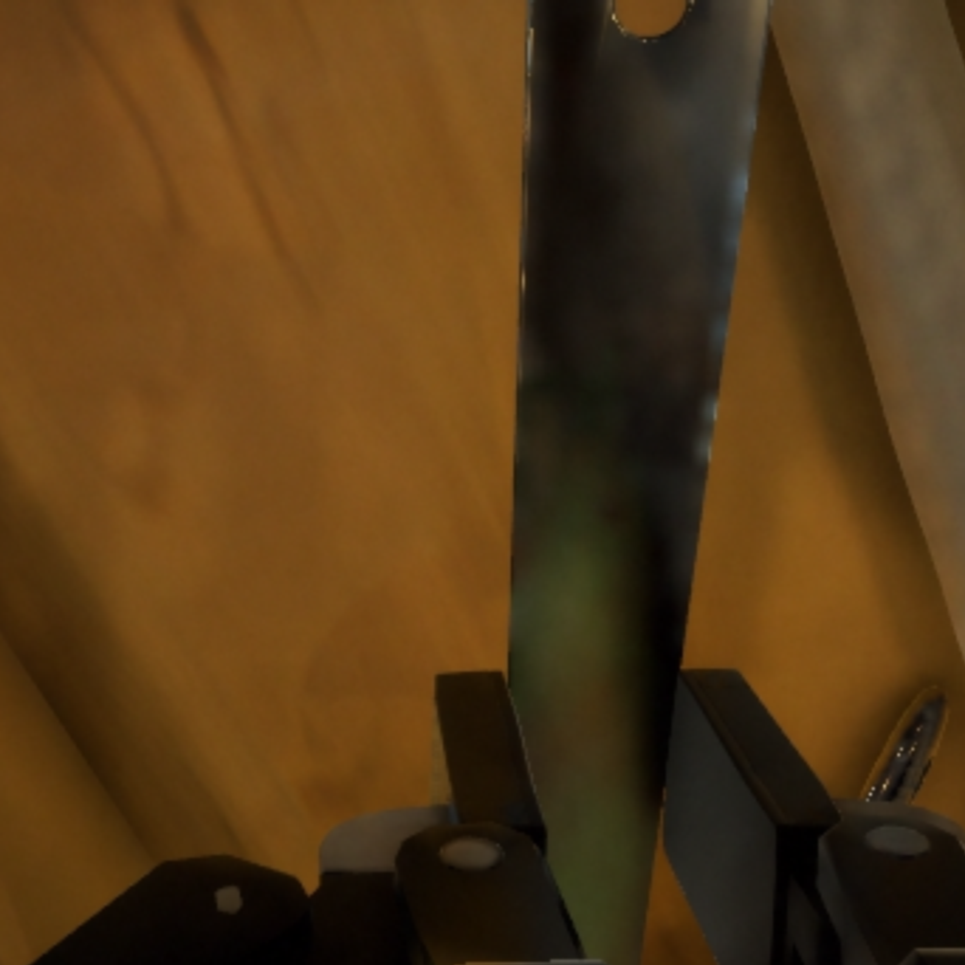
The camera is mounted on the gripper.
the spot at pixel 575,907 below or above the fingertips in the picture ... below
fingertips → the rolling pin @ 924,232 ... 14.9cm
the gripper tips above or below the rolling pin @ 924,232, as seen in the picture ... below
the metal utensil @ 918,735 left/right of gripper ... right
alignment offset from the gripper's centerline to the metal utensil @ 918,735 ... right: 10.2cm, then down: 7.4cm
